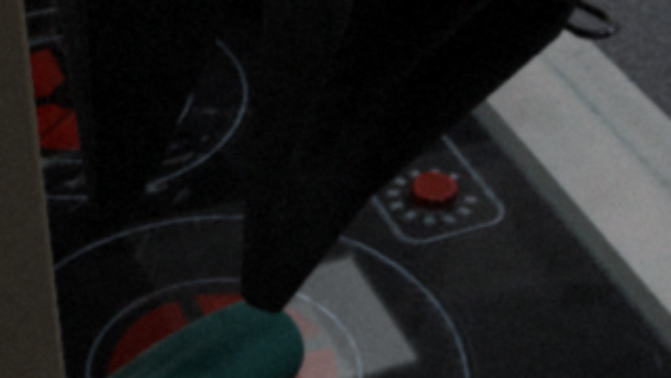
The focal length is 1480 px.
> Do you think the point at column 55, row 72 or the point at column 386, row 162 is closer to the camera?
the point at column 386, row 162
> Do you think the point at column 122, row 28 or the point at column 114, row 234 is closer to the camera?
the point at column 122, row 28
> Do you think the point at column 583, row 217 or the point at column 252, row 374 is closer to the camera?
the point at column 252, row 374
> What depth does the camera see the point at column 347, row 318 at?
~341 millimeters
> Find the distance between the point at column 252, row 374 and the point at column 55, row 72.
~147 millimeters
